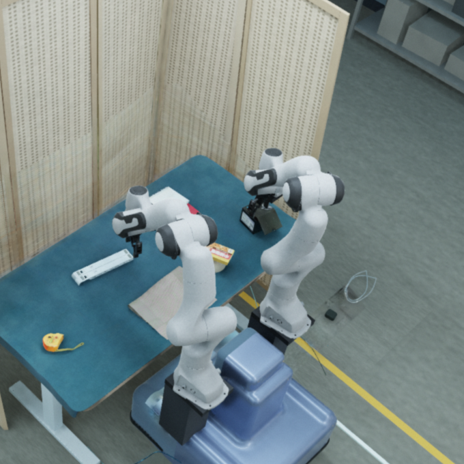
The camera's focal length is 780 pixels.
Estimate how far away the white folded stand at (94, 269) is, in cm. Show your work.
True span ≈ 27.7 cm
Edge pixels: (74, 279), (130, 253)
Apparent span = sqrt((130 - 74)^2 + (279 - 253)^2) = 62 px
Distance from the camera = focal length * true span / apparent span = 780 * 27.7 / 62 = 348.5 cm
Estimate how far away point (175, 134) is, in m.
4.052
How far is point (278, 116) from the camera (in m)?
3.453
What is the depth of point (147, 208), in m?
2.799
